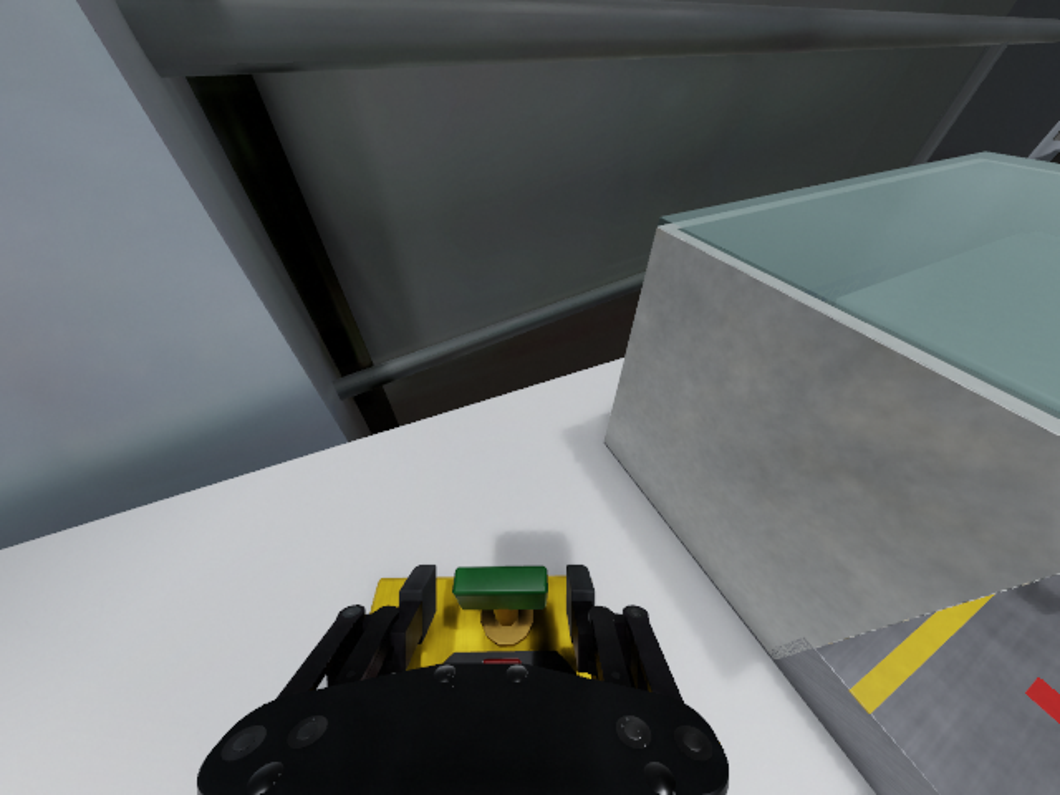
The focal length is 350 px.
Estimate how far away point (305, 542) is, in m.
0.218
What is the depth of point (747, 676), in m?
0.172
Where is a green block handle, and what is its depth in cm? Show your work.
Location: (504, 611)
Opposite edges: (460, 606), (544, 606)
Span in pixels = 544 - 460 = 84 px
Physical span ≈ 3.2 cm
Depth = focal length · physical span / span in pixels = 350 · 3.2 / 84 = 13.3 cm
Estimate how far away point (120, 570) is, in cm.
20.7
